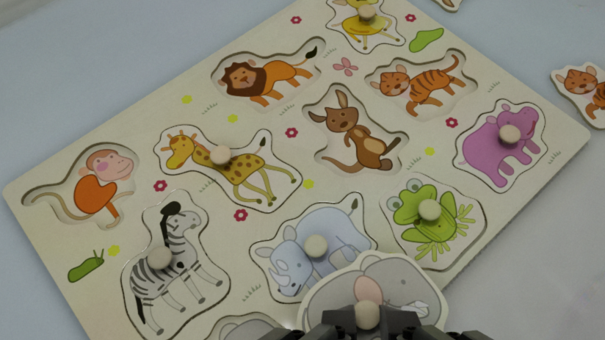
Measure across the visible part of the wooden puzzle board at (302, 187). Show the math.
Real span ≈ 29.1 cm
Endpoints: (83, 327), (496, 64)
Span in the image = sqrt((496 - 83)^2 + (327 - 64)^2) = 490 px
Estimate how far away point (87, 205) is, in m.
0.290
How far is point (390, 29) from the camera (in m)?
0.355
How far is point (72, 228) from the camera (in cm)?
28.0
